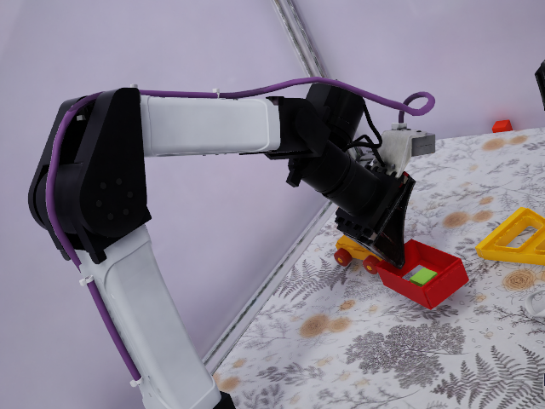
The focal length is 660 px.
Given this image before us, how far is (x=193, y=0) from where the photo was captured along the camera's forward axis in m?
1.088

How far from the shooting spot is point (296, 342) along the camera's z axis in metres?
0.919

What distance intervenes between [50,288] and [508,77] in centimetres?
78.8

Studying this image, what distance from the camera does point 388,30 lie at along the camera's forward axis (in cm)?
116.5

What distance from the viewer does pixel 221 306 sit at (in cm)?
111.1

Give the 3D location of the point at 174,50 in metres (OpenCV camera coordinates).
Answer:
(-0.155, -0.245, 1.056)

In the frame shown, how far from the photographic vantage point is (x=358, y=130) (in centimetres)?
135.0

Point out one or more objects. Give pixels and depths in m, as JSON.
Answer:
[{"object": "red open box", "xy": [423, 256], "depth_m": 0.868}, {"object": "yellow toy trestle", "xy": [484, 248], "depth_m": 0.883}]

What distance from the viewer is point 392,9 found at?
44.72 inches

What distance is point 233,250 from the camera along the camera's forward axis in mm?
1135

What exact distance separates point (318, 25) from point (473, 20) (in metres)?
0.294

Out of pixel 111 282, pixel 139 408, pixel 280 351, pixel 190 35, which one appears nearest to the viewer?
pixel 111 282

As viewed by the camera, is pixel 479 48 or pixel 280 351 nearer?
pixel 280 351

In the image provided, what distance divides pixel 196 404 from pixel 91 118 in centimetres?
27.7

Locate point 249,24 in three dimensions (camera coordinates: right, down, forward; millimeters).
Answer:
(-42, -321, 1181)

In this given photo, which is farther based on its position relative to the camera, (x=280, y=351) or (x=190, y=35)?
(x=190, y=35)

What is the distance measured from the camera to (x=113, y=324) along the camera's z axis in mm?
589

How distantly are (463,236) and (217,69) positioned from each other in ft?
1.606
